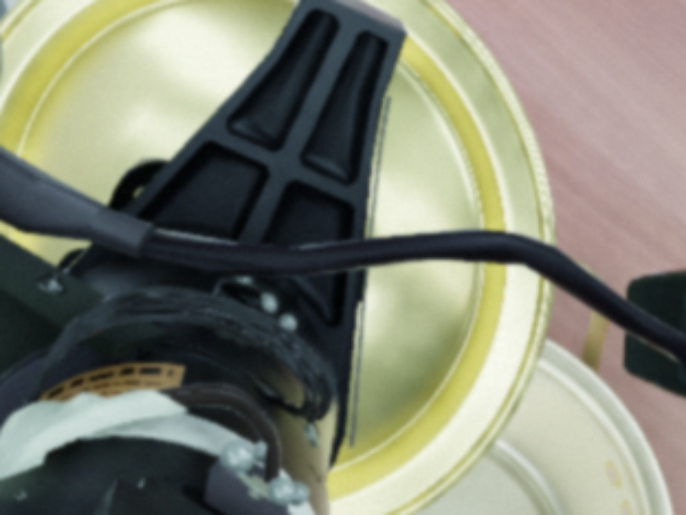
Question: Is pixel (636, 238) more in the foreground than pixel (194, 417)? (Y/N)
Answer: N

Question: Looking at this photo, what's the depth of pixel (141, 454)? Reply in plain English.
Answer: The estimated depth of pixel (141, 454) from the camera is 189 millimetres.

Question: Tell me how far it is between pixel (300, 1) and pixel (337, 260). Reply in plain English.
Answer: The direct distance between pixel (300, 1) and pixel (337, 260) works out to 58 millimetres.

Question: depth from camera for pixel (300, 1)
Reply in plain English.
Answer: The range from the camera to pixel (300, 1) is 257 millimetres.

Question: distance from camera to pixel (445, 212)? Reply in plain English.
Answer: Looking through the camera, pixel (445, 212) is about 362 millimetres away.

